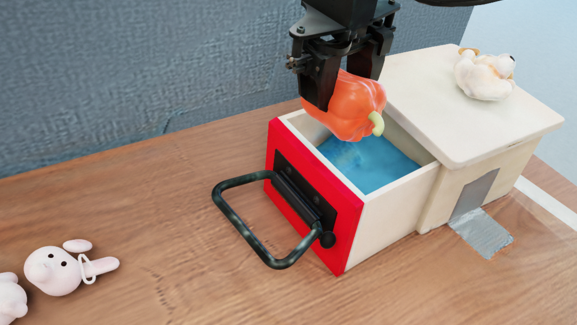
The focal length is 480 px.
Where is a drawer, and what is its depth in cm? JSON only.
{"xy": [364, 220], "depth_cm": 36.8}
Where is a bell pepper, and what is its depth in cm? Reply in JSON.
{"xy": [352, 105], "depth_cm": 33.4}
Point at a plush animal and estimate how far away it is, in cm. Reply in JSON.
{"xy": [63, 272], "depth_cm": 34.1}
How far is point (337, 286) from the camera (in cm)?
39.7
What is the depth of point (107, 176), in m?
0.446
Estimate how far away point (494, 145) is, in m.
0.397
